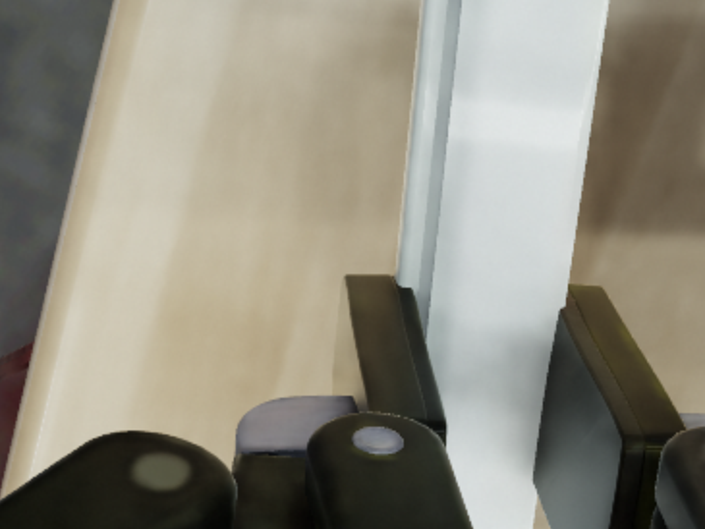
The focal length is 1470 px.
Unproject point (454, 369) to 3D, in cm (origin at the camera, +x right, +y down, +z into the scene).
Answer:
(1.1, 1.2, 16.2)

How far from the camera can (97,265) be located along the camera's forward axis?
10.75 inches

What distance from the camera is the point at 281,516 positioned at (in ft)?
0.402

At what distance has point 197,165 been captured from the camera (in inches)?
10.49

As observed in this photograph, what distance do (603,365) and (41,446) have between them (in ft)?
0.546

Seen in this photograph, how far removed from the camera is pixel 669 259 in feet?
0.929

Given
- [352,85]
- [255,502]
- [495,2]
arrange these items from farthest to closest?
[352,85] → [495,2] → [255,502]

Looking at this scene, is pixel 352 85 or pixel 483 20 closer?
pixel 483 20

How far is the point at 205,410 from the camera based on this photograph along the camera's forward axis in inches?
11.34

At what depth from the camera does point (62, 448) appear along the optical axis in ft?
0.948

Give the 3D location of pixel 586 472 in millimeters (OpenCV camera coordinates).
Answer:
(23, 20, 147)

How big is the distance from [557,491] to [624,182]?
5.04 inches

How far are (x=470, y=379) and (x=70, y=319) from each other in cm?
13.3

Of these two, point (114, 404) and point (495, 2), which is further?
point (114, 404)

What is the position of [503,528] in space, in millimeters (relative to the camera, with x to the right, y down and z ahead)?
(17, 30, 170)

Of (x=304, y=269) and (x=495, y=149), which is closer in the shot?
(x=495, y=149)

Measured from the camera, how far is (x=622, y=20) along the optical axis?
263 mm

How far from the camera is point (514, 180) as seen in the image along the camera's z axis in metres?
0.154

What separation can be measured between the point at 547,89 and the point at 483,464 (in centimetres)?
4.4

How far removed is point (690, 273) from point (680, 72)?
0.040 meters

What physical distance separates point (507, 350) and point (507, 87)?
0.097 feet

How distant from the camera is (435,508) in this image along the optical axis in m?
0.114

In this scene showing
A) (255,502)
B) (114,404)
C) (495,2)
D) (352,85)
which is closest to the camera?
(255,502)
